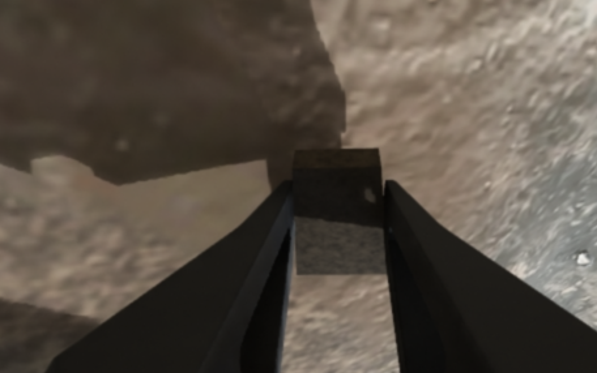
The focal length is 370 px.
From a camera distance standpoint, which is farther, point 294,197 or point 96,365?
point 294,197

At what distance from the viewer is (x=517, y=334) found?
4.8cm

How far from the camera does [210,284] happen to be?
63 mm

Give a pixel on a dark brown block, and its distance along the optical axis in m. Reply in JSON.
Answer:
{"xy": [337, 211], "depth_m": 0.114}

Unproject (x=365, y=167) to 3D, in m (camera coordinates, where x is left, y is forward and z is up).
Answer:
(-0.018, 0.099, 0.005)

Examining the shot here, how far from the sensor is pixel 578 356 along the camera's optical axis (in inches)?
1.74

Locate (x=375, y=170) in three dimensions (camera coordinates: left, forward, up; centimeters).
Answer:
(-2.1, 9.9, 0.4)

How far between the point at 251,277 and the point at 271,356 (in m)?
0.037

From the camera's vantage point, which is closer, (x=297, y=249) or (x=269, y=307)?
(x=269, y=307)

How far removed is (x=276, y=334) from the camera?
9.7 centimetres

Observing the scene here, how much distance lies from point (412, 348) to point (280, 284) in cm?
3.7

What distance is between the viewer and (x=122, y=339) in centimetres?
5.2

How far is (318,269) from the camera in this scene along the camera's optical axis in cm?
13.9

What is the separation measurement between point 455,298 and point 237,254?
0.126 feet

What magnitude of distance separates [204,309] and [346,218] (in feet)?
0.216

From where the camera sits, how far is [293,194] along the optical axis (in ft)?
0.358

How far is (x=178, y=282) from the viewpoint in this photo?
6.4 centimetres

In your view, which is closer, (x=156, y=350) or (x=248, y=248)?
(x=156, y=350)
